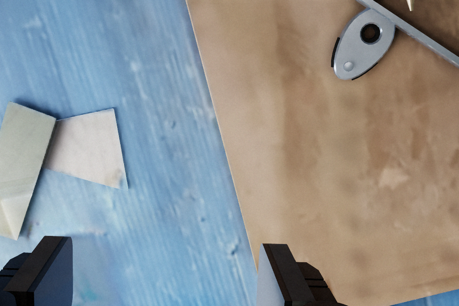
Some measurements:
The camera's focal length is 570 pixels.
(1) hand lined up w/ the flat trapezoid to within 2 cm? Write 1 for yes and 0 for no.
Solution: 0
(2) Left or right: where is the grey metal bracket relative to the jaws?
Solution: Right
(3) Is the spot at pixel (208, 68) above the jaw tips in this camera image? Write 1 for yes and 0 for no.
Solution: 1
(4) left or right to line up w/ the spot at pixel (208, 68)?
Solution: Right
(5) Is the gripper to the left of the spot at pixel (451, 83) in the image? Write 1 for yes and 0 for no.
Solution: 1
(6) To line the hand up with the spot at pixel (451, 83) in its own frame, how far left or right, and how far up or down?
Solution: 12.6 cm to the right, then 4.3 cm up
